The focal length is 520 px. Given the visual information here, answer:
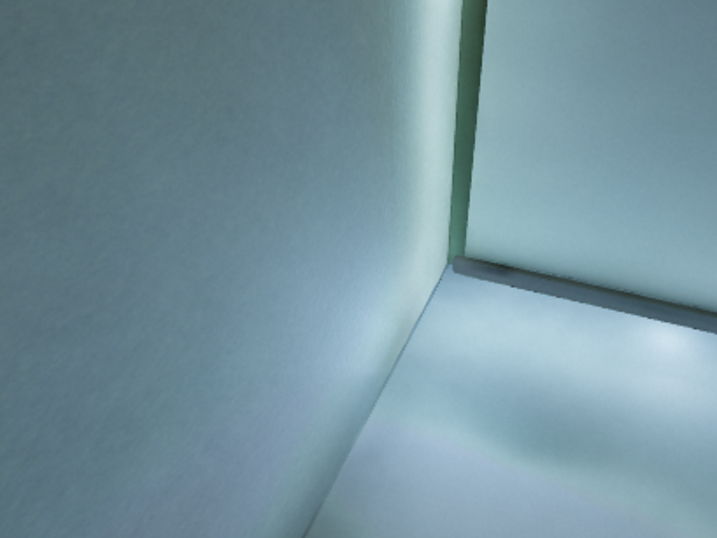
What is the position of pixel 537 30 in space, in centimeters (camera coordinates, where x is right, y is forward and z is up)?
(10.5, 29.6, 13.7)

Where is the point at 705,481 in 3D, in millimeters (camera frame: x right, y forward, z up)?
(225, 299, -138)

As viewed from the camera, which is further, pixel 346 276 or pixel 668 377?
pixel 668 377

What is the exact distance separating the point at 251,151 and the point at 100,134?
5.8 centimetres

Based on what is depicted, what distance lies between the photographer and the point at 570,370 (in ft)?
1.250

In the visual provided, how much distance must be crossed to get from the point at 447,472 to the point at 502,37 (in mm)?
271

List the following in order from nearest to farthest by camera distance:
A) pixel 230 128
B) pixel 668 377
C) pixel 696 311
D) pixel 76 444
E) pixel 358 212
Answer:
1. pixel 76 444
2. pixel 230 128
3. pixel 358 212
4. pixel 696 311
5. pixel 668 377

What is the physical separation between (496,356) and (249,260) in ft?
0.859

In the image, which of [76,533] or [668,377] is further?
[668,377]

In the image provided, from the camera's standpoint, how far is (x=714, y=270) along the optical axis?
322 millimetres

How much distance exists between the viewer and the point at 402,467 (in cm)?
33.1

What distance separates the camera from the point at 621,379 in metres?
0.370

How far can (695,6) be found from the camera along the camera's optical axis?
0.833 feet

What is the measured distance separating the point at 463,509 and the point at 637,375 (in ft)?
0.584

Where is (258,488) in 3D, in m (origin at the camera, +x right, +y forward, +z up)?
(-0.044, 0.240, -0.101)

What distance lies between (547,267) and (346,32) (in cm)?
23.5

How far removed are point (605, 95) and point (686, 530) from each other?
0.265 metres

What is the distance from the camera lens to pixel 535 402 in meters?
0.361

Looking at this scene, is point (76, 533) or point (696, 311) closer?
point (76, 533)

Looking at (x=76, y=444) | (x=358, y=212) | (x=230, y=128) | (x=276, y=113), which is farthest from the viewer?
(x=358, y=212)

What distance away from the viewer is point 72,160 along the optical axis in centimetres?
12.7

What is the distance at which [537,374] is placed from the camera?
0.381m

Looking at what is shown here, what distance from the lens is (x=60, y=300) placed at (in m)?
0.131
